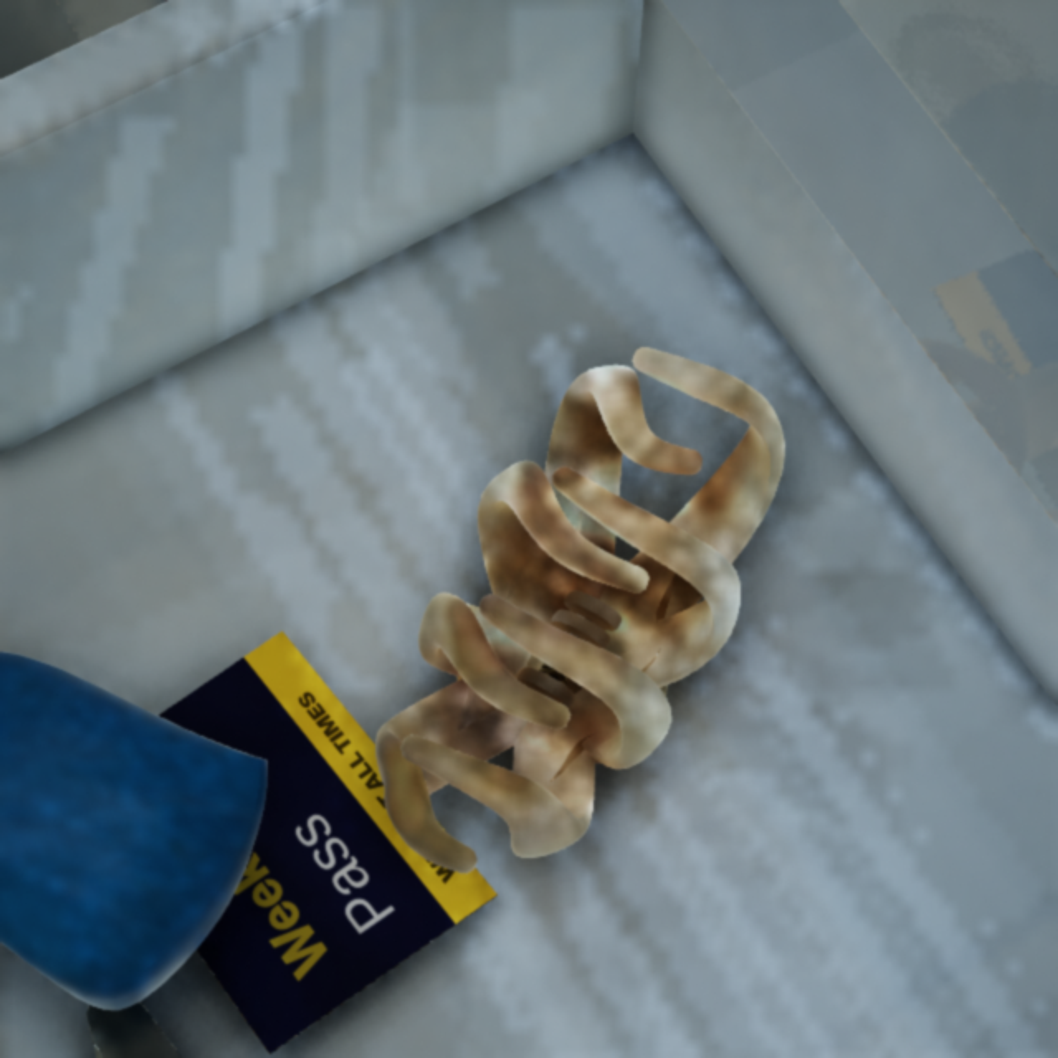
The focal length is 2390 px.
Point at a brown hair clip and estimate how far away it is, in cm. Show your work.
Position in the image: (554, 678)
Edges: (487, 573), (692, 672)
Span in the image = sqrt((692 - 487)**2 + (672 - 573)**2) = 228 px
True span ~ 3.3 cm
Depth = focal length * true span / span in the image = 2390 * 3.3 / 228 = 34.6 cm
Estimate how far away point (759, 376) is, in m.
0.372
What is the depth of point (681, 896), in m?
0.337
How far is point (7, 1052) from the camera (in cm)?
32.7
